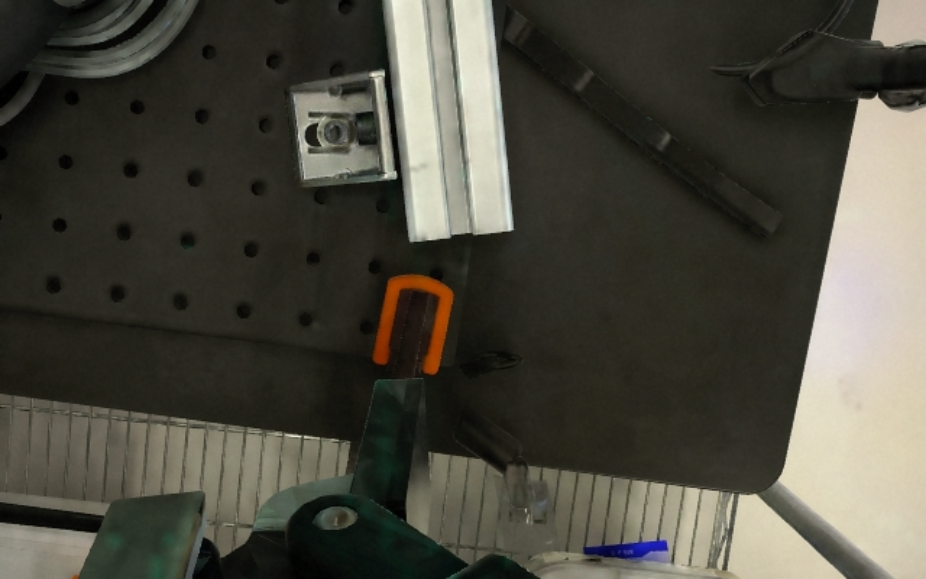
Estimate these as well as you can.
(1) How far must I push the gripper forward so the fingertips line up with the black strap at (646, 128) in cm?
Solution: 26.8 cm
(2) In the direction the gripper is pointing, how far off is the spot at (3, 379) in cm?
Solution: 22.5 cm
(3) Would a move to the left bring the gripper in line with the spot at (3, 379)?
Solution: yes
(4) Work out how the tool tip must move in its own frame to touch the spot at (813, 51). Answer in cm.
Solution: right: 9.9 cm, up: 2.7 cm, forward: 26.2 cm
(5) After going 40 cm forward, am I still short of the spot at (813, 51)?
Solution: no
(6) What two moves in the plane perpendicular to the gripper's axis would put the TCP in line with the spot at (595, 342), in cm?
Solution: right: 1.5 cm, down: 9.7 cm
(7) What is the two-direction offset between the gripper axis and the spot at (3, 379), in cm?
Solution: left: 23.4 cm, down: 10.5 cm
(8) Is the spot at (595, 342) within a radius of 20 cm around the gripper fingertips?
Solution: no
